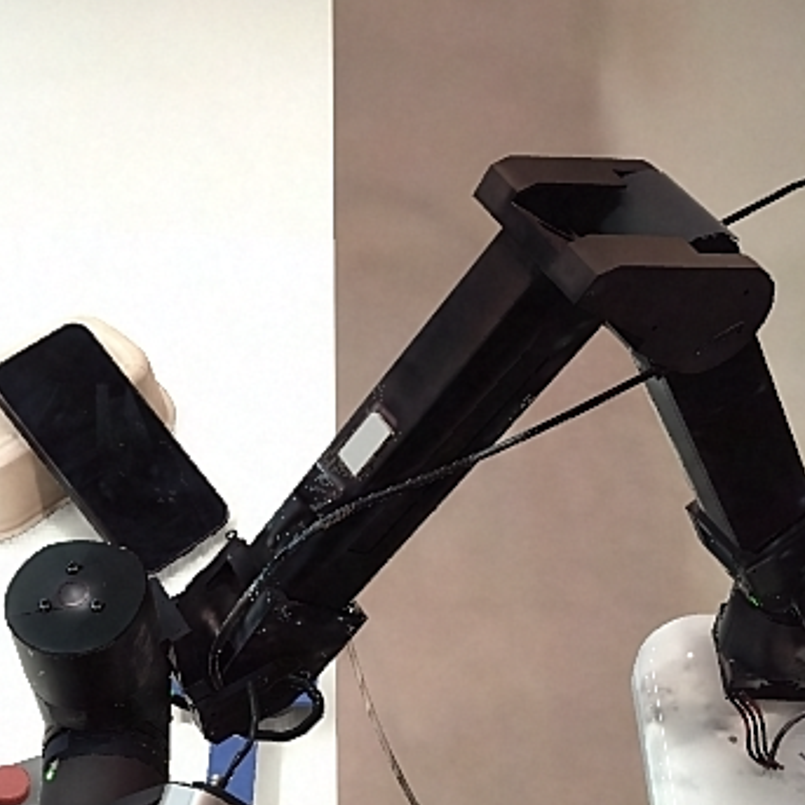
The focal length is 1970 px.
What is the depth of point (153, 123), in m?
1.520
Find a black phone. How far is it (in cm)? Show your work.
Location: (71, 407)
Edge pixels: (27, 347), (189, 553)
Apparent size = √((189 - 27)² + (553 - 347)²) = 262 px
Real size ≈ 16.2 cm
Depth = focal length · real size / apparent size = 1970 · 16.2 / 262 = 121.8 cm
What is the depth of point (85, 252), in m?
1.409
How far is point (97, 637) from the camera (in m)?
0.806
